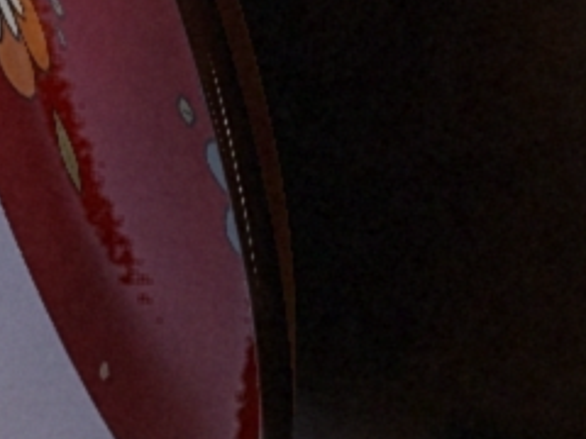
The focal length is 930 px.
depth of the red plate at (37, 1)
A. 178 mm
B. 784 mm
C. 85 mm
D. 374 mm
A.
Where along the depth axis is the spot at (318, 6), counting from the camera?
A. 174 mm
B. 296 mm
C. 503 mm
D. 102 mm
D.
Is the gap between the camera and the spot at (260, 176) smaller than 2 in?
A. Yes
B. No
B.
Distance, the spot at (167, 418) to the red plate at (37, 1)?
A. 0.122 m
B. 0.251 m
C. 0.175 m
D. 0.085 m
D.
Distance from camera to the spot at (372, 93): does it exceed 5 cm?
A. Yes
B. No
A.
